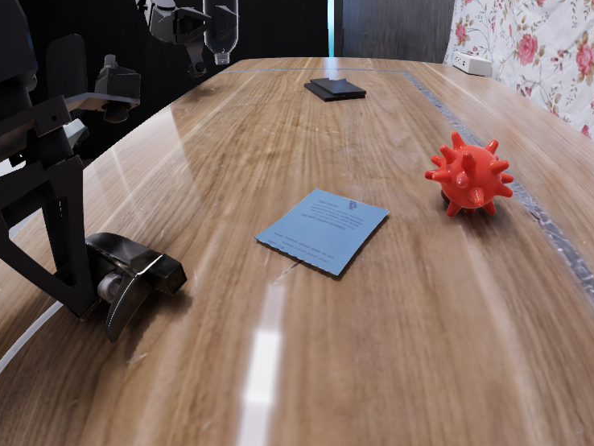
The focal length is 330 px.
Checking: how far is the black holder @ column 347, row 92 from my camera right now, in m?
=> Around 0.485m.
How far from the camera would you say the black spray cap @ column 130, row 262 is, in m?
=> Around 0.170m.
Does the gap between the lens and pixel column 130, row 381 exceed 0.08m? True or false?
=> True.
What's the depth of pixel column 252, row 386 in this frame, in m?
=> Around 0.137m.
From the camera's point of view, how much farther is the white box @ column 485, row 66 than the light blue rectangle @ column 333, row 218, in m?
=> Around 0.476m.
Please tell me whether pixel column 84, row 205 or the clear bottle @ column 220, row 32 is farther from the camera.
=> The clear bottle @ column 220, row 32.
